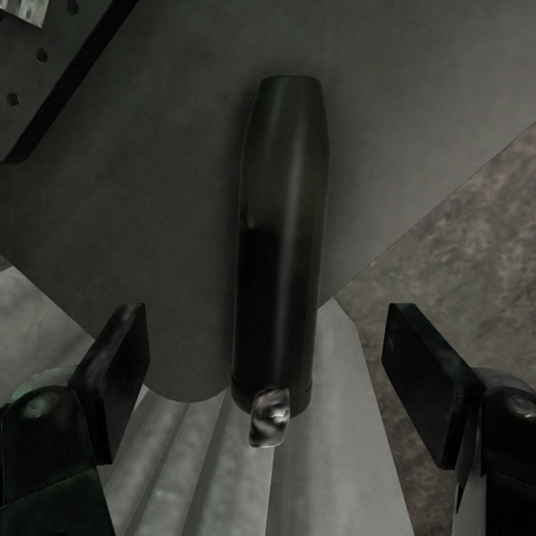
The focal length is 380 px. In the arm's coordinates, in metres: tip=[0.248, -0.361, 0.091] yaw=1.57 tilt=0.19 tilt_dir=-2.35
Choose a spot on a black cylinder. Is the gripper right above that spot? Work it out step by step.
Black cylinder: at (273, 143)
Where the gripper would land: (270, 281)
Gap right in the picture ≈ 0.000 m
Gap up in the picture ≈ 0.056 m
Picture right, in the arm's axes = (cos(yaw), sin(yaw)) = (cos(1.57), sin(1.57)) = (0.001, 1.000)
Picture up, in the arm's axes = (-sin(yaw), cos(yaw)) = (-1.000, 0.001)
Move = gap right · picture right + gap up · picture up = 0.000 · (0.001, 1.000) + 0.056 · (-1.000, 0.001) = (-0.056, 0.000) m
Target = tip + move = (0.248, -0.361) + (-0.056, 0.000) = (0.192, -0.361) m
Distance to move = √((-0.056)² + 0.000²) = 0.056 m
Lined up (within 0.02 m)? 0.056 ≥ 0.02, so no
